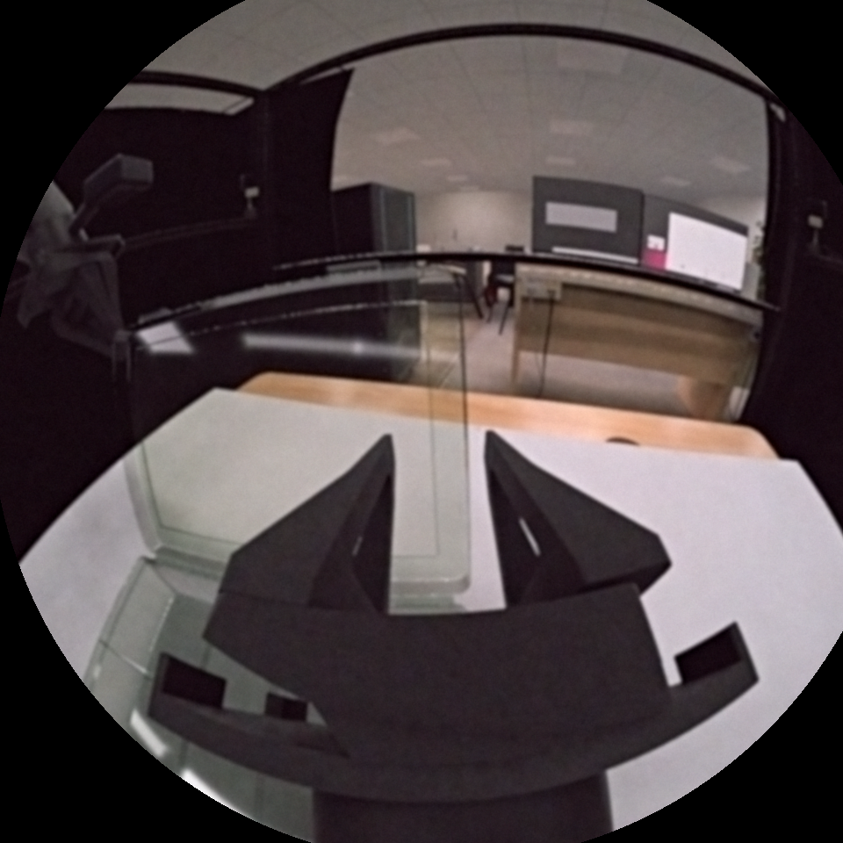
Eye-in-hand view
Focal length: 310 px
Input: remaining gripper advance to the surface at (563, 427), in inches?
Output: 6.3
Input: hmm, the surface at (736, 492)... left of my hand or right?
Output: right
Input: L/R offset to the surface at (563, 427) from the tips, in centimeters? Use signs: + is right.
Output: 13.8
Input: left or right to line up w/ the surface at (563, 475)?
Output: right
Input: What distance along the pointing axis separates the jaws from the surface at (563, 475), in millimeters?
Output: 68
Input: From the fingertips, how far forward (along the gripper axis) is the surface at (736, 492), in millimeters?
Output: 11
